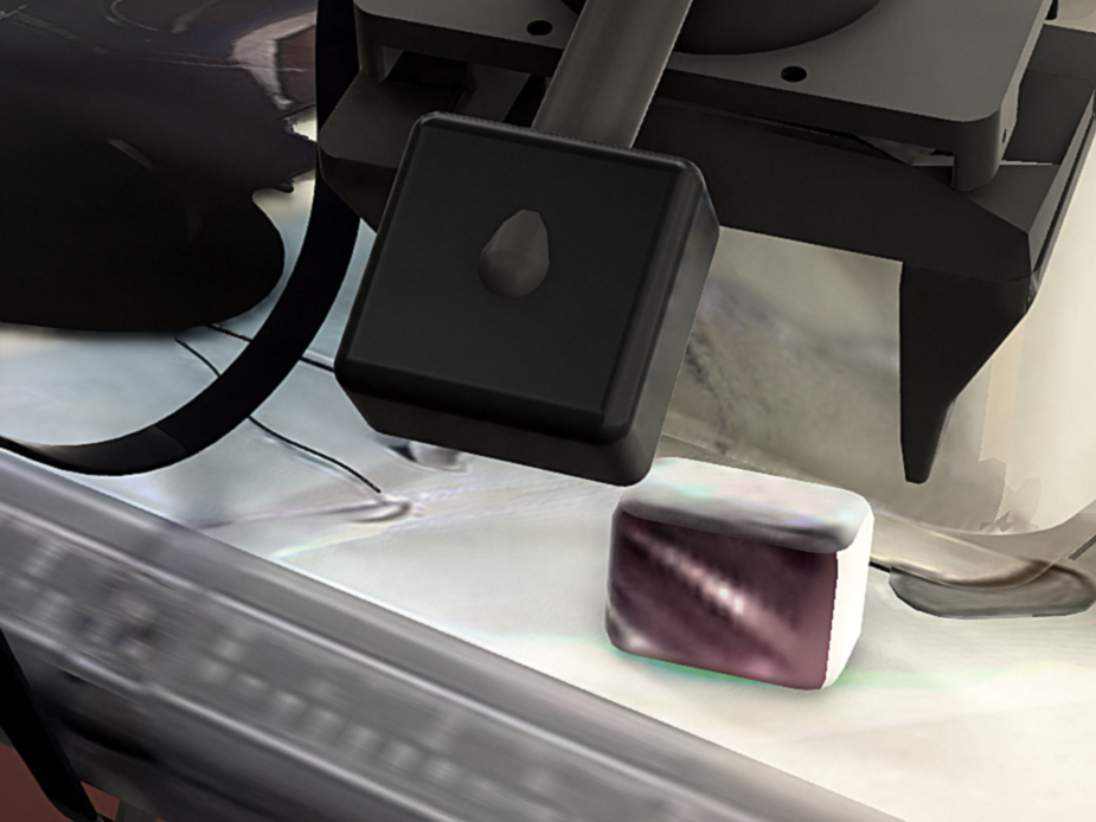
Any idea how wide the small rounded block is? 0.050 m
Guess how far the black cord at x=332, y=263 is from the lens. 0.627 m
